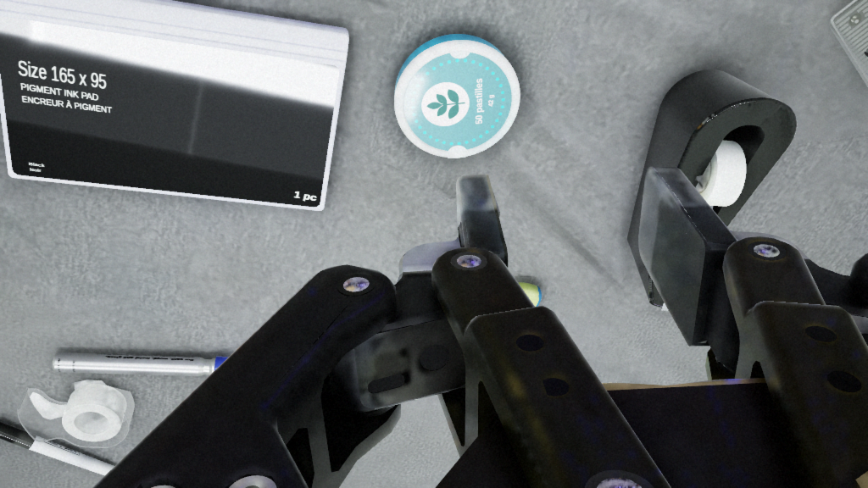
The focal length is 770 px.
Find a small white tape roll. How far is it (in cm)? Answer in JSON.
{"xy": [88, 406], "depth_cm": 57.9}
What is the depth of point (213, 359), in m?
0.586
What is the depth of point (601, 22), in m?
0.466
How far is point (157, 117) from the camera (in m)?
0.452
